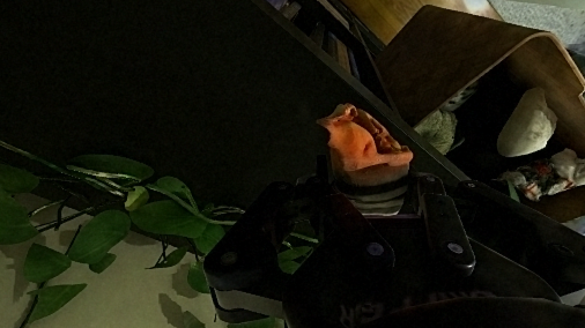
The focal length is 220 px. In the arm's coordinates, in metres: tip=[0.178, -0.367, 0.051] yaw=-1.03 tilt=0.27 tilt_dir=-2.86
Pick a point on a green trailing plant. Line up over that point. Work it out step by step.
Green trailing plant: pixel (9, 226)
Where the gripper would land: (353, 130)
Gap right in the picture ≈ -0.320 m
Gap up in the picture ≈ -0.068 m
Picture right, in the arm's axes = (cos(yaw), sin(yaw)) = (cos(-1.03), sin(-1.03)) = (0.515, -0.857)
Picture up, in the arm's axes = (-sin(yaw), cos(yaw)) = (0.857, 0.515)
Move = gap right · picture right + gap up · picture up = -0.320 · (0.515, -0.857) + (-0.068) · (0.857, 0.515) = (-0.223, 0.239) m
New position = tip + move = (0.178, -0.367) + (-0.223, 0.239) = (-0.045, -0.128) m
Length of the move = √((-0.223)² + 0.239²) = 0.327 m
Lined up before moving (within 0.02 m)? 0.327 ≥ 0.02, so no
